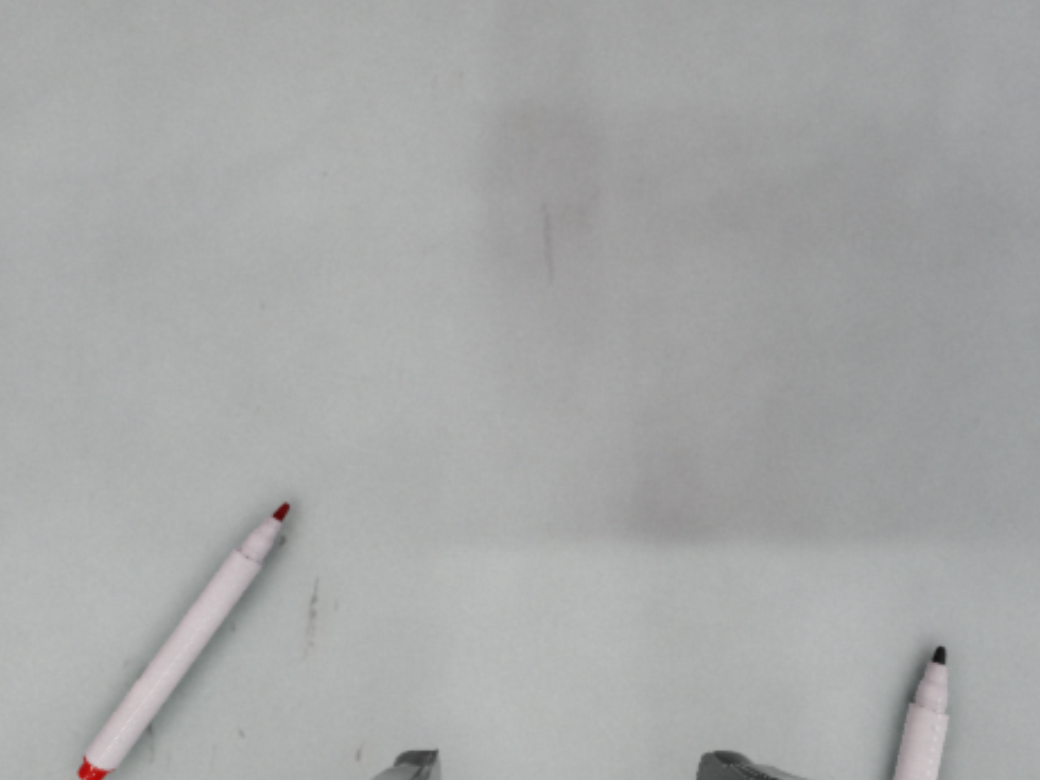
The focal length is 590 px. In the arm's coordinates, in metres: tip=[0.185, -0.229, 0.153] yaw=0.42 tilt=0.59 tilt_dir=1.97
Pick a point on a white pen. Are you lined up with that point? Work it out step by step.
White pen: pixel (907, 778)
Where the gripper would land: (541, 663)
Offset right in the picture ≈ 0.099 m
Offset up in the picture ≈ -0.030 m
Picture right, in the arm's axes = (cos(yaw), sin(yaw)) = (cos(0.42), sin(0.42)) = (0.913, 0.408)
Picture up, in the arm's axes = (-sin(yaw), cos(yaw)) = (-0.408, 0.913)
Move = offset right × picture right + offset up × picture up = 0.099 × (0.913, 0.408) + (-0.030) × (-0.408, 0.913) = (0.103, 0.013) m
Goal = tip + move = (0.185, -0.229) + (0.103, 0.013) = (0.288, -0.216) m
Distance to move = √(0.103² + 0.013²) = 0.104 m
Lined up (within 0.02 m)? 0.104 ≥ 0.02, so no
